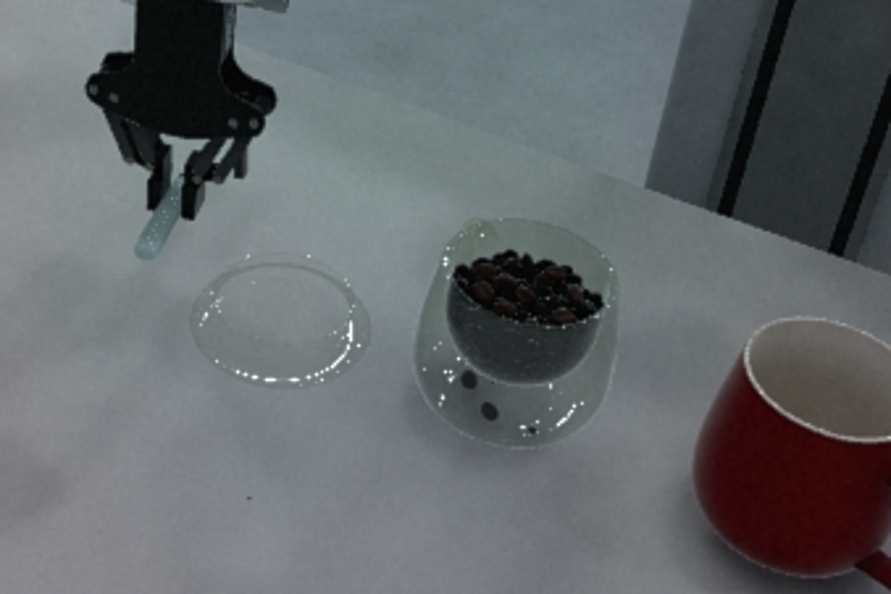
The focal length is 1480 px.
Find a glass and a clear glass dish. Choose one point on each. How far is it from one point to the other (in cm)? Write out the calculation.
Glass: at (548, 398), depth ≈ 66.8 cm
Clear glass dish: at (277, 337), depth ≈ 74.5 cm
Difference in the image plane ≈ 12.7 cm
Depth difference = 74.5 - 66.8 = 7.7 cm
Total distance = sqrt(difference in the image plane^2 + depth difference^2) = sqrt(12.7^2 + 7.7^2) = 14.9 cm
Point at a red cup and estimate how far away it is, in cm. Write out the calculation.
Position in the image: (802, 471)
Edges: (811, 578), (863, 331)
Span in the image = sqrt((863 - 811)^2 + (578 - 331)^2) = 252 px
True span ≈ 11.0 cm
Distance = focal length * true span / span in the image = 1480 * 11.0 / 252 = 64.6 cm
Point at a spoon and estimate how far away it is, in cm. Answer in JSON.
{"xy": [148, 237], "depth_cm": 71.6}
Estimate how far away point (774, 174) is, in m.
1.056
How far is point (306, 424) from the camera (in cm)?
69.9
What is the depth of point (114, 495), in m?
0.651
